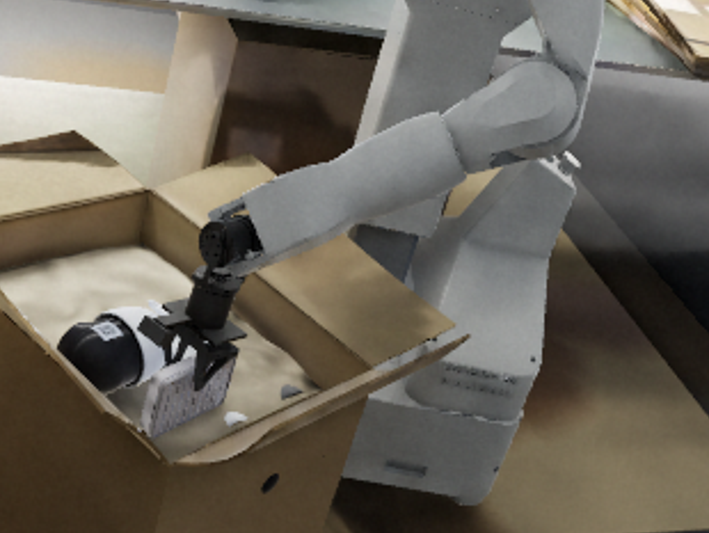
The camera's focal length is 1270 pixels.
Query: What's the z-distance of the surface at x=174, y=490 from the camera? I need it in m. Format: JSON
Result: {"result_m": 1.63}
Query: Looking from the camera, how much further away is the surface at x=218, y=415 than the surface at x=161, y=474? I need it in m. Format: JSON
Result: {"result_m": 0.24}
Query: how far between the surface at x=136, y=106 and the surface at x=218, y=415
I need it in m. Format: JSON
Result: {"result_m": 1.73}
